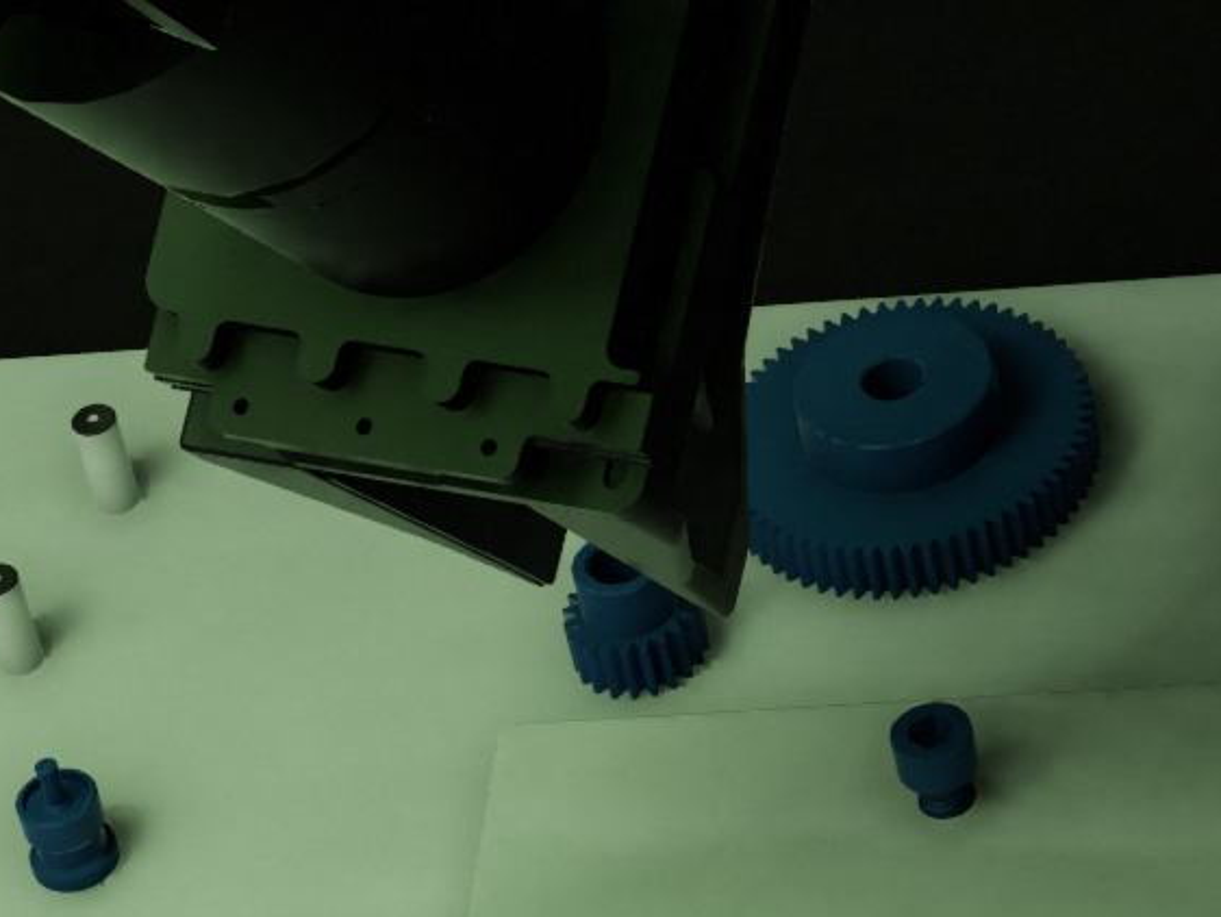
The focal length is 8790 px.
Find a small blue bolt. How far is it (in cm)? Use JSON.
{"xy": [939, 781], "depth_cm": 136.4}
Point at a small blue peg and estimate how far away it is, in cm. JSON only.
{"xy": [81, 859], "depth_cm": 142.0}
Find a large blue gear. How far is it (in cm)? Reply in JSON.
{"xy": [930, 424], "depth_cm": 142.5}
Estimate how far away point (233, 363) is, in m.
1.246
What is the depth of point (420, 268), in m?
1.215
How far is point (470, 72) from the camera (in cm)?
118.4
